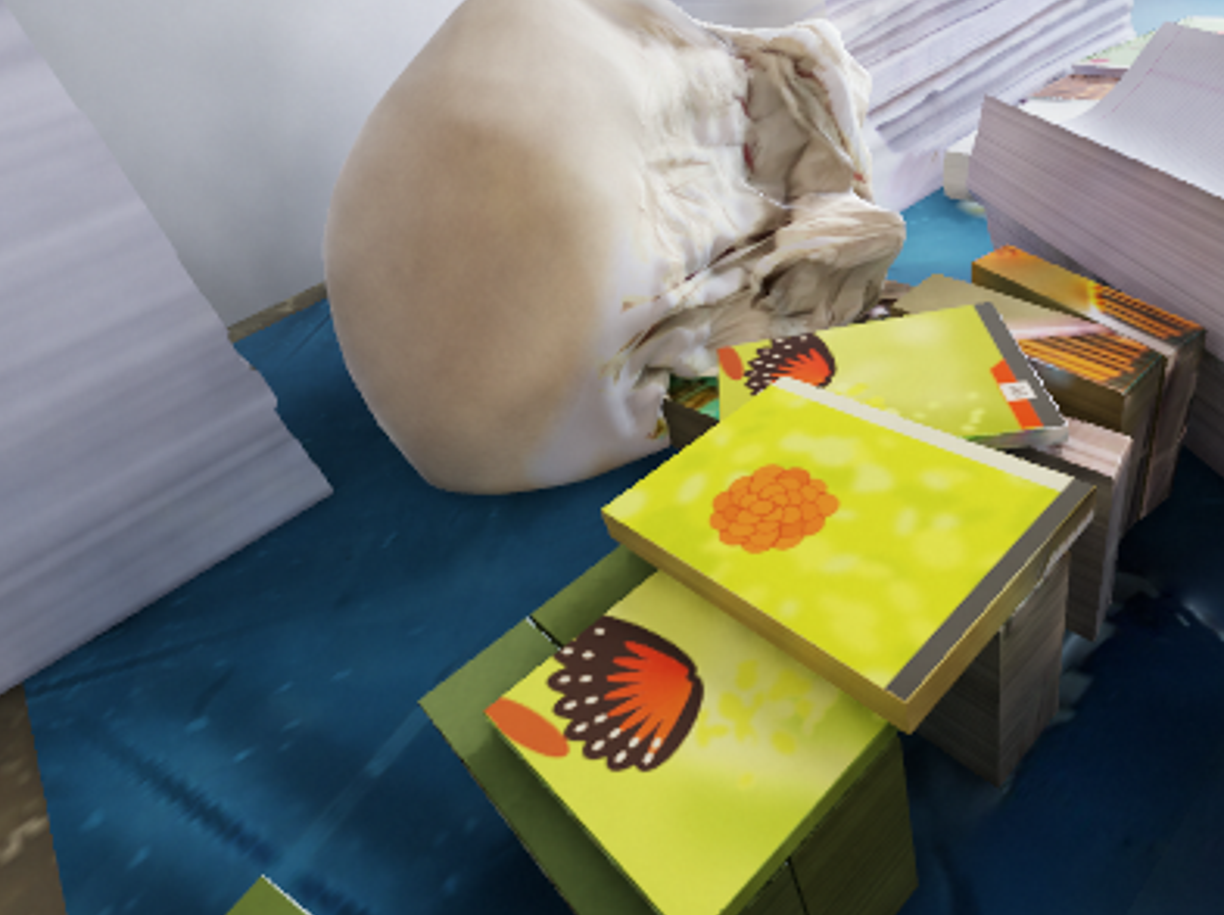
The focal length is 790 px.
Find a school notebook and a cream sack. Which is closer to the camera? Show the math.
School notebook: at (643, 739), depth ≈ 38.8 cm
Cream sack: at (531, 244), depth ≈ 74.2 cm
Depths: 38.8 < 74.2
Closer: school notebook
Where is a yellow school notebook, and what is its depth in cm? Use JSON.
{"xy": [808, 471], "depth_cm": 47.9}
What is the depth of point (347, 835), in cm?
58.6
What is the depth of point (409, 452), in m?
0.891
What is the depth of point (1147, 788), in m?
0.493
